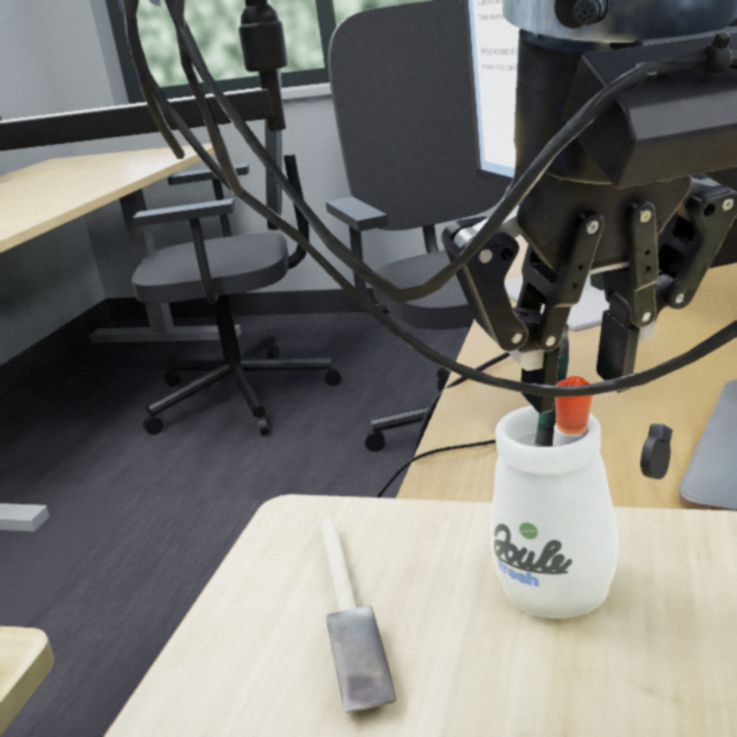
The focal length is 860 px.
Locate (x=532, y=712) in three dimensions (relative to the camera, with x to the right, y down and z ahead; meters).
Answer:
(0.077, 0.162, 0.403)

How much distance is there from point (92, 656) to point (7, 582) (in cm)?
41.4

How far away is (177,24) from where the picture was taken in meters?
0.279

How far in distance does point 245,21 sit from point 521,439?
0.354 meters

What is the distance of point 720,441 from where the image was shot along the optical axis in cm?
75.3

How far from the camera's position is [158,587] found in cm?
191.1

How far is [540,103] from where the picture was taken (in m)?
0.331

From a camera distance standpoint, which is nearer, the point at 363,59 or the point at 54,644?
the point at 54,644

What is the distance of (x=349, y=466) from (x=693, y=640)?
188.5 centimetres

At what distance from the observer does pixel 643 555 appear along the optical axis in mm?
500

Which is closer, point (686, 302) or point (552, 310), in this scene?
point (552, 310)

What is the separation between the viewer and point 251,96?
622mm

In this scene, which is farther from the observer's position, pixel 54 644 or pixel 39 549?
pixel 39 549

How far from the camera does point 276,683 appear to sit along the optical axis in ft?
1.452

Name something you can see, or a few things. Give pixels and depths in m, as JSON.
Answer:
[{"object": "white jar", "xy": [548, 565], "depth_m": 0.440}]

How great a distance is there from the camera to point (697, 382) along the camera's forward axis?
34.94 inches

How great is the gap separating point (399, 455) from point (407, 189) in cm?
71.1

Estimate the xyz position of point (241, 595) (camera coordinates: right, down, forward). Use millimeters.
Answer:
(-76, 136, 514)
